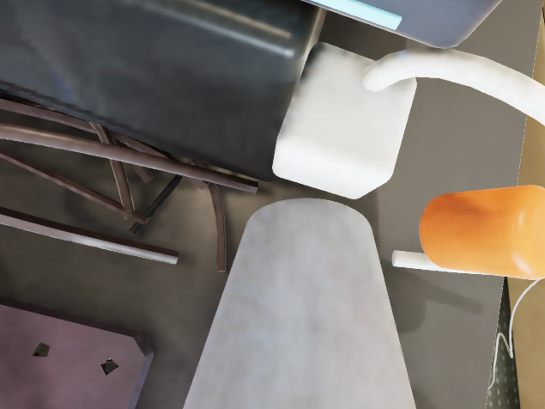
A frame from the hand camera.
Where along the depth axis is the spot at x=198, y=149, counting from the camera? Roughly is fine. 15 cm
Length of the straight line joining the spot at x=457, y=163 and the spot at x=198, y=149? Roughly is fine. 13 cm
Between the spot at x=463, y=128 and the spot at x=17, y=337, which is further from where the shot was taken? the spot at x=463, y=128
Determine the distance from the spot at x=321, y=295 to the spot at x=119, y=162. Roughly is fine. 11 cm
